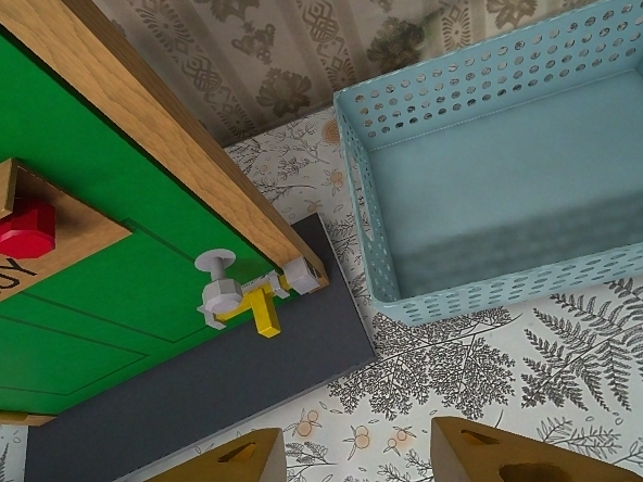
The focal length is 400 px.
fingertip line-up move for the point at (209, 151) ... Left 6.8 centimeters and up 4.6 centimeters.
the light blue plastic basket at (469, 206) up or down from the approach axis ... Down.
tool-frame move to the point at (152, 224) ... Left 10.5 centimeters, up 0.5 centimeters and forward 14.0 centimeters.
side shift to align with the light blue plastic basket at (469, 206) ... Right 11.5 centimeters.
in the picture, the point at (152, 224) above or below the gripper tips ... Above.
